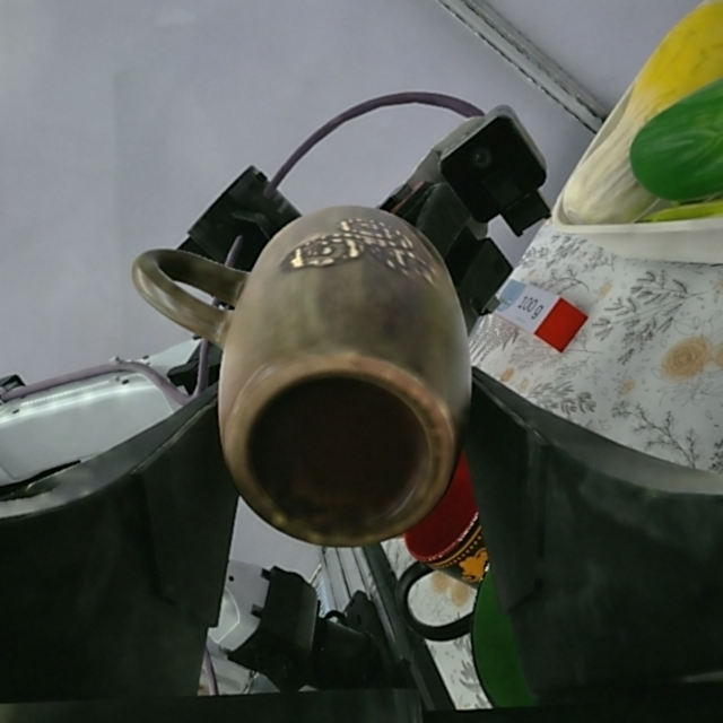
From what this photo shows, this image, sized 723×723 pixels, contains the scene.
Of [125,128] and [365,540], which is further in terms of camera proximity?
[125,128]

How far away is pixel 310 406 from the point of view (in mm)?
91

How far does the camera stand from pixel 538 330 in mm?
541

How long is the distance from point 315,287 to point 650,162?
1.426 feet

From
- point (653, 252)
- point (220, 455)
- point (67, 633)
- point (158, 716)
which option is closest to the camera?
point (158, 716)

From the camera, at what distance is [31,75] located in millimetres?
663

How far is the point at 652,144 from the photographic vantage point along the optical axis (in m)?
0.421

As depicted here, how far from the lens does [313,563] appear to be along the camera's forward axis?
84.9cm

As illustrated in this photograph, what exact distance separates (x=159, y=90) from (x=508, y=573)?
775 mm

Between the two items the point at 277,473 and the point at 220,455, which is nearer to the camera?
the point at 277,473

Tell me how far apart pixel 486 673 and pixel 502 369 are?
0.417m

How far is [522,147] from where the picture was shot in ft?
0.806

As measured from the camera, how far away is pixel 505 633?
0.300 metres

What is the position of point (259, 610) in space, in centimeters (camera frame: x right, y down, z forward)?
(-9.3, 22.6, 46.7)

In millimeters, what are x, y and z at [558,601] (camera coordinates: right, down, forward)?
(34, 41, 89)

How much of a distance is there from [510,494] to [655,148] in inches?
16.77

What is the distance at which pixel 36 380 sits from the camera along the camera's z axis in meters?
0.723
